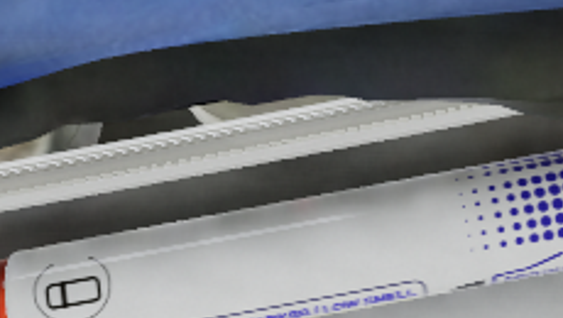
<question>distance from camera to point (x=539, y=162)?
a. 4.8 inches
b. 8.1 inches
c. 2.9 inches</question>
<answer>b.</answer>
<question>how far between point (x=336, y=15) and point (x=539, y=162)
a. 1.7 inches
b. 1.1 inches
c. 2.8 inches</question>
<answer>c.</answer>
<question>Which is nearest the camera out of point (x=370, y=199) and point (x=336, y=15)?
a. point (x=370, y=199)
b. point (x=336, y=15)</question>
<answer>b.</answer>
<question>camera distance: point (x=321, y=35) less than point (x=285, y=245)?
a. No
b. Yes</question>
<answer>b.</answer>
